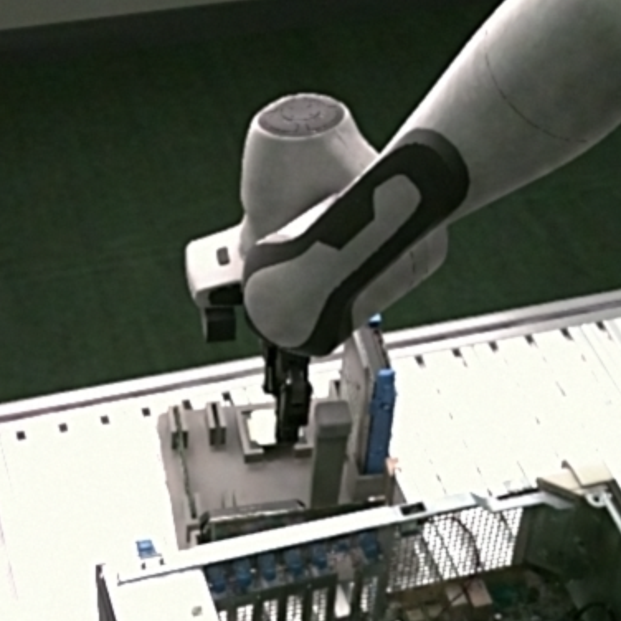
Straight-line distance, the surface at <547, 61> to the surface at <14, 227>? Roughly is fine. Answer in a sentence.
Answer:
A string stretched from the surface at <547, 61> to the surface at <14, 227> would measure 212 cm.
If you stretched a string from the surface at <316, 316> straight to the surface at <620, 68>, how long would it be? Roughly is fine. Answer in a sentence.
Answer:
The surface at <620, 68> lies at a distance from the surface at <316, 316> of about 31 cm.
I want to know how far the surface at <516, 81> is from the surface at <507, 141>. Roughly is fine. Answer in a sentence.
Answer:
distance from the surface at <516, 81> to the surface at <507, 141> is roughly 5 cm
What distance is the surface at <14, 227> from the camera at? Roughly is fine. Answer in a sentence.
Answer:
From the lens, the surface at <14, 227> is about 303 cm away.
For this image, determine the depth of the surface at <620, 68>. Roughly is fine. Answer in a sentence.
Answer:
Seen from the camera, the surface at <620, 68> lies at a depth of 101 cm.
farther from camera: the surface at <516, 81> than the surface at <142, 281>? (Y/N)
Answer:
N
